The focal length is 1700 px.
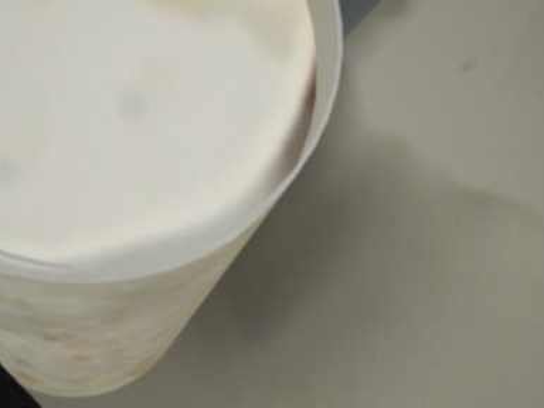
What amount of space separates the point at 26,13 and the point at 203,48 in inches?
1.15

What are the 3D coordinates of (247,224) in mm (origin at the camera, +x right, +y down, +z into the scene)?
(-4, 3, 273)

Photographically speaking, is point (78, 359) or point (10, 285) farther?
point (78, 359)

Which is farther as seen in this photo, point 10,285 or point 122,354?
point 122,354

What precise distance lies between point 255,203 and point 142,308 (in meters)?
0.037

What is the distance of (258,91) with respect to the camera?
277 mm

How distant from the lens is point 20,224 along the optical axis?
0.265 metres

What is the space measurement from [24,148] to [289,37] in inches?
1.86

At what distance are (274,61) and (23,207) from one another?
0.048 metres

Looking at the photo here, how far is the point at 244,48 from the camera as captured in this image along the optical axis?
0.278 m

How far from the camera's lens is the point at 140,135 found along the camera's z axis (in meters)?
0.271

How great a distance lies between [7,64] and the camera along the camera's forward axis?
0.891ft

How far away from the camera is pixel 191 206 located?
271 millimetres

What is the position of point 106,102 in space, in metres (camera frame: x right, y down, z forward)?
(-0.026, -0.016, 0.272)

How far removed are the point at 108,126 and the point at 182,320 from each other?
7.5cm

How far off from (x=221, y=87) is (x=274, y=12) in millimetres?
16

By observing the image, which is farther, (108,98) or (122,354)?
(122,354)

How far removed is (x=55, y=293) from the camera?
28.1 cm

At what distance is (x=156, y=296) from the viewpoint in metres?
0.294

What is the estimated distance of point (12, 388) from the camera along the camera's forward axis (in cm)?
34.5

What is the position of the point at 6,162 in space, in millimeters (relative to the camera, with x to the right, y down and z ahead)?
(-42, -7, 268)
